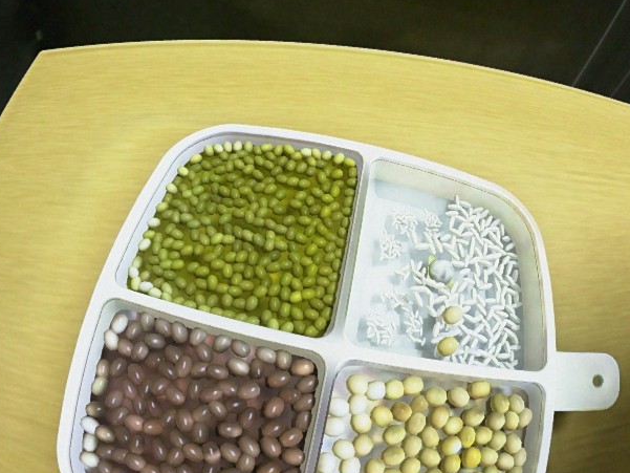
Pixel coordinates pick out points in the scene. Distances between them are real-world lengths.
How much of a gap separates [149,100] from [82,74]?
0.06 metres

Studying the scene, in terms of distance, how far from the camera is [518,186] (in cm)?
18.4

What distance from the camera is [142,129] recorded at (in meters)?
0.18

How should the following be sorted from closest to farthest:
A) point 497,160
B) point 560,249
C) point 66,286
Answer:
point 66,286
point 560,249
point 497,160

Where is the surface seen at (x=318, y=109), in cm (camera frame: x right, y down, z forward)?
(0.2, -6.4, 19.4)

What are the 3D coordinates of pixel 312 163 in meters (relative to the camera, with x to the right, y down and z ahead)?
(-0.001, -0.029, 0.154)

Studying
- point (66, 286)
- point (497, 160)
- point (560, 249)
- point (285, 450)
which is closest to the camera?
point (285, 450)

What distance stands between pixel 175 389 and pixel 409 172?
0.12 metres

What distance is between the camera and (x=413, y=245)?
0.526 feet

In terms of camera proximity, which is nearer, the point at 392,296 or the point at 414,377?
the point at 414,377

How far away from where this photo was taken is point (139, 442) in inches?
4.13

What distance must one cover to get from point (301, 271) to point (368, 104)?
0.353 feet

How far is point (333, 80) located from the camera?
205 millimetres

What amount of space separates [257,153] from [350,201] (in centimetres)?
4.3

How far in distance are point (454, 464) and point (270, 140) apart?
13.9 centimetres

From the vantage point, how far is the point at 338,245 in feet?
0.47

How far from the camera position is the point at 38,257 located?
0.473 feet

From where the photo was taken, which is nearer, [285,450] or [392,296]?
[285,450]

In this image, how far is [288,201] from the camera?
0.491 feet

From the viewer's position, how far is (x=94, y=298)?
0.12 meters

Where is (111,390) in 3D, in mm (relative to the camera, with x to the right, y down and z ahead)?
(-68, 53, 114)

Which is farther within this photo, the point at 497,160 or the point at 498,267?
the point at 497,160

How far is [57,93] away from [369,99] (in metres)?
0.18
